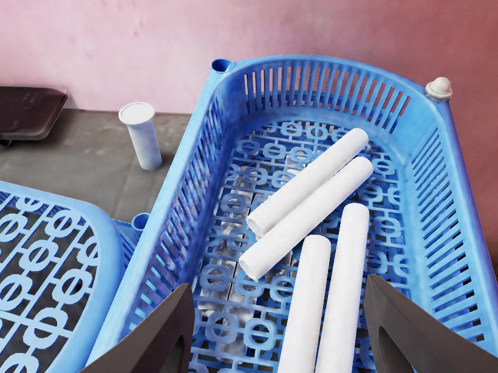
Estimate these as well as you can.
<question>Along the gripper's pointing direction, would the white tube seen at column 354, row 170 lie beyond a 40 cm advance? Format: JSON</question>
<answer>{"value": false}</answer>
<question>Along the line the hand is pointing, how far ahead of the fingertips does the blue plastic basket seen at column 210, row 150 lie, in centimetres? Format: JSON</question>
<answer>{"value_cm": 18.3}</answer>
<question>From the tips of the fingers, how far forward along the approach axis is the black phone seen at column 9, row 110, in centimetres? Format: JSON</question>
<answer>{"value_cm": 27.5}</answer>
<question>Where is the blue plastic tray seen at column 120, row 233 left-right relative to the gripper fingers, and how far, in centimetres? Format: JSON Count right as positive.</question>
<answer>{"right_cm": -10.9}</answer>
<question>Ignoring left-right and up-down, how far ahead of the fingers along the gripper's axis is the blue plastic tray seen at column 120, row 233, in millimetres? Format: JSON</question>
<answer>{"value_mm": 124}</answer>
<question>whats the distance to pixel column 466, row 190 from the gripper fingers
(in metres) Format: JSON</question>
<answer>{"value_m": 0.181}</answer>
